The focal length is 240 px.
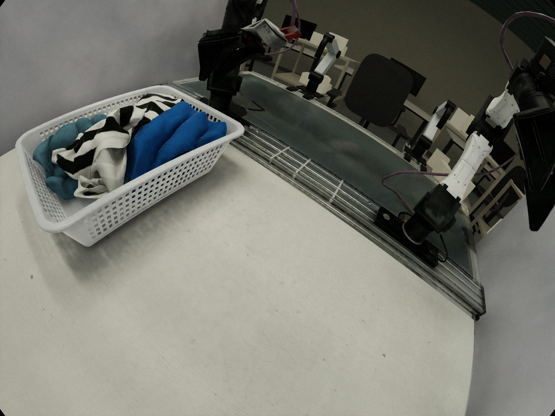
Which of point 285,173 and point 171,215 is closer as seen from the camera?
point 171,215

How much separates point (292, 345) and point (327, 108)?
957 millimetres

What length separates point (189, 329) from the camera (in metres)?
0.247

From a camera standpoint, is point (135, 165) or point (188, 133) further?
point (188, 133)

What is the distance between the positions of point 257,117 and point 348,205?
0.376 m

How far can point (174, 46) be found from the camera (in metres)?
0.620

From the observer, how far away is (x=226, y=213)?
1.283ft

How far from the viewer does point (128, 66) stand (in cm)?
53.2

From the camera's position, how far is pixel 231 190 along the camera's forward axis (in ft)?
1.422

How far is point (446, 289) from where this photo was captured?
452 mm

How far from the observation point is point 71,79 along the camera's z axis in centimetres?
39.4

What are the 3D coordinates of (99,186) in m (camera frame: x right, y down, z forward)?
(-0.228, -0.027, 0.241)

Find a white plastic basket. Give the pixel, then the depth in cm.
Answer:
[109, 216], 30.4 cm

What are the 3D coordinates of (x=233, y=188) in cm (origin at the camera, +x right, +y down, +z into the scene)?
(-8.4, -3.7, 43.8)

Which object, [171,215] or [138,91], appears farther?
[138,91]

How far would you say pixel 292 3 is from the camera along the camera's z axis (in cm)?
29.3

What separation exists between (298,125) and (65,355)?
77.9cm

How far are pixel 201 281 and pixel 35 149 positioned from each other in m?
0.344
